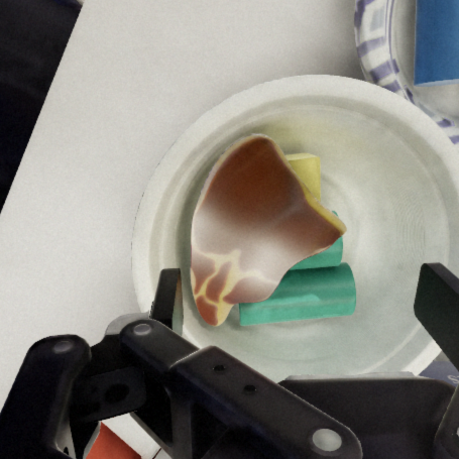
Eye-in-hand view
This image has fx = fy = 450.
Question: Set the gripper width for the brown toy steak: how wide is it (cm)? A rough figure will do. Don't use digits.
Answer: seven centimetres

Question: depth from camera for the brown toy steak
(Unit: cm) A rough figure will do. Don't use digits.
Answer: twenty centimetres

